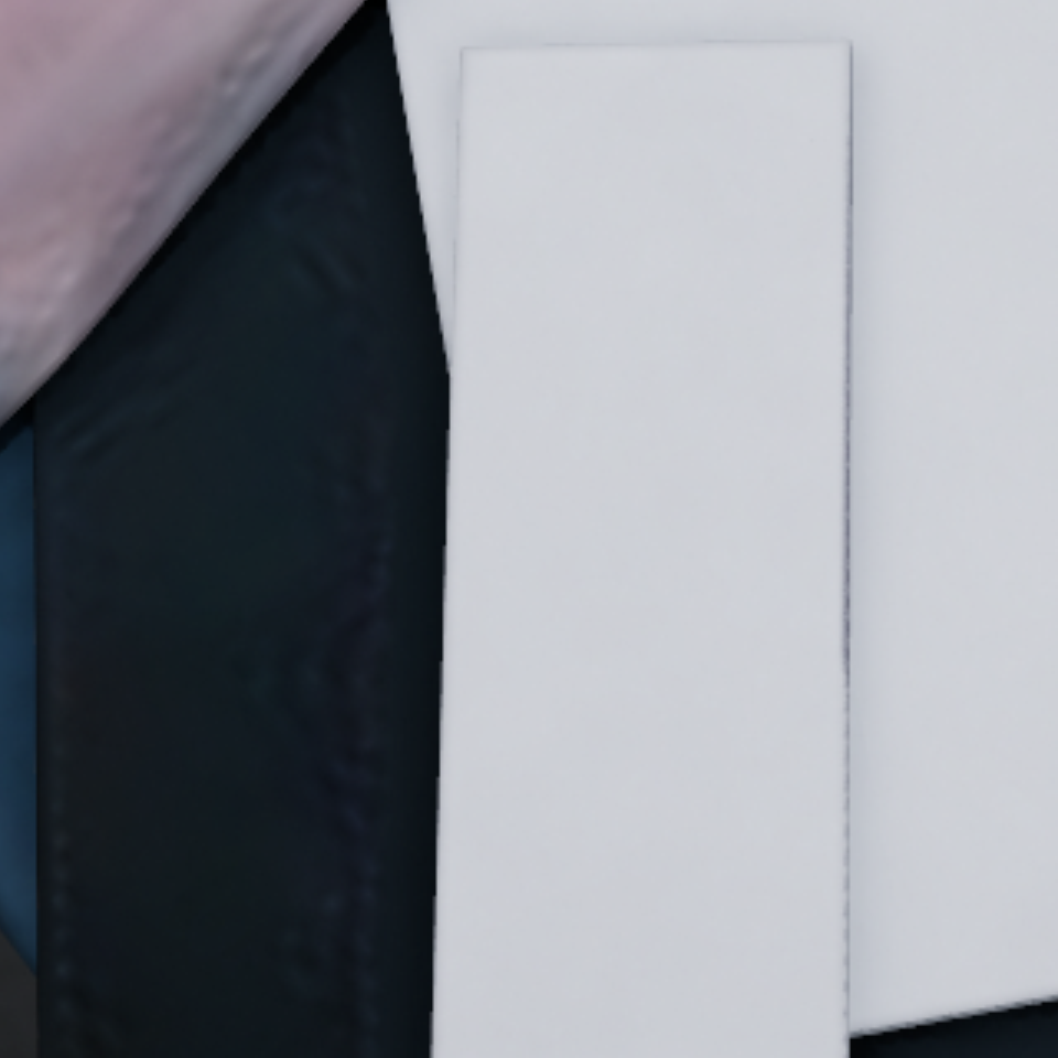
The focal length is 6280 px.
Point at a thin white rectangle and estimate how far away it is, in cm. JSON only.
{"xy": [626, 874], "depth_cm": 106.7}
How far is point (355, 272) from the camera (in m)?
1.106
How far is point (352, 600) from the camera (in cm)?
109.2
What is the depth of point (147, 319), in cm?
110.6
